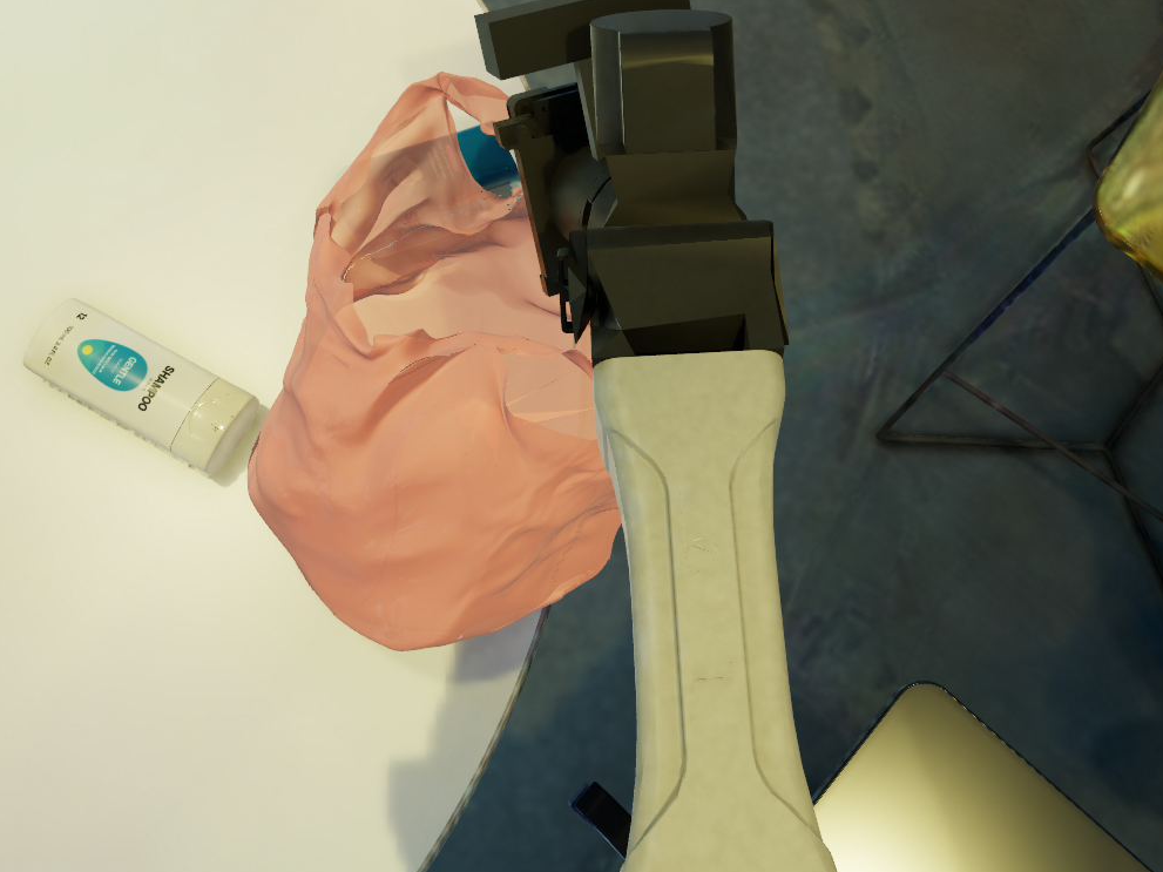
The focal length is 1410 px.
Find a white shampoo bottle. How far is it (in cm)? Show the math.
Location: (122, 385)
Edges: (96, 409), (140, 333)
Size in pixels = sqrt((140 - 96)^2 + (409 - 333)^2) = 88 px
Actual size ≈ 4.5 cm
Distance from the camera = focal length * actual size / size in pixels = 1410 * 4.5 / 88 = 72.1 cm
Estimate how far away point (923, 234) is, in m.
1.982
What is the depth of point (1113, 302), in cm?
196.2
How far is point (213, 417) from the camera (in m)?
0.733
